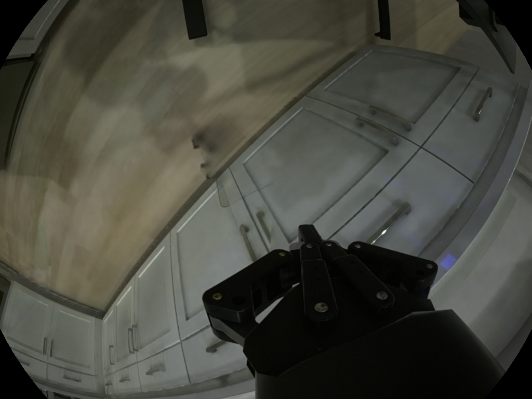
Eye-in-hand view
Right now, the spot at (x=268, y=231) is 16 inches from the gripper tips.
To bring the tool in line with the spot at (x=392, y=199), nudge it right.
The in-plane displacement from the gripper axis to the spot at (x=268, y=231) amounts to 1 inch left and 6 inches down.
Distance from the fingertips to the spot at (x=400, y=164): 16 inches.
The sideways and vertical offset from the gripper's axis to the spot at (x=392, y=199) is 10 inches right and 1 inch down.
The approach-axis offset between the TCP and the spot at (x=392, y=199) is 9 inches.
